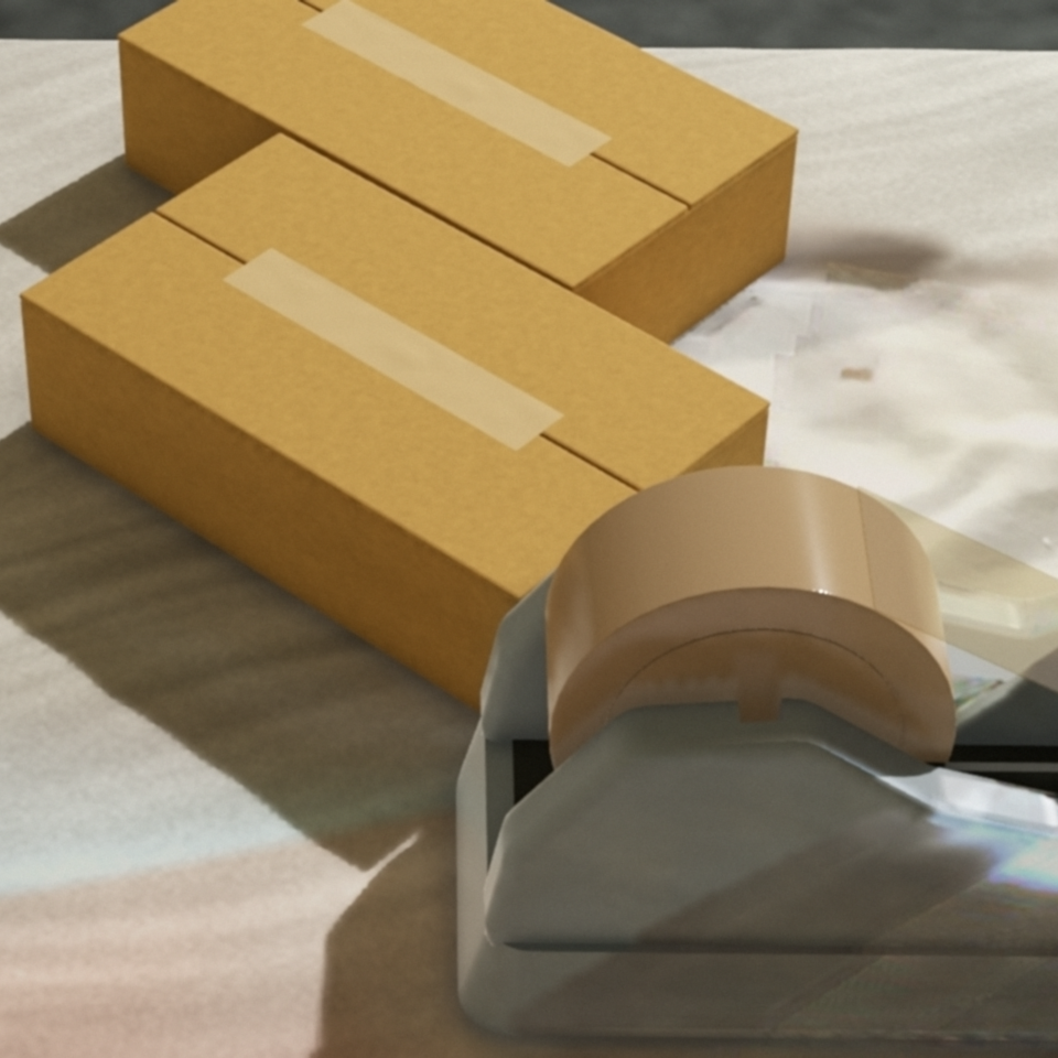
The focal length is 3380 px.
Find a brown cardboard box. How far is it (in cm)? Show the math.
Location: (401, 335)
Edges: (266, 577), (479, 241)
Span in pixels = √((479 - 266)² + (577 - 241)²) = 398 px
True span ≈ 12.9 cm
Distance = focal length · true span / span in pixels = 3380 · 12.9 / 398 = 109.6 cm
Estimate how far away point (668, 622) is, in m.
0.83
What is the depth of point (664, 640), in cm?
83.9
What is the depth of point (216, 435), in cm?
100.2
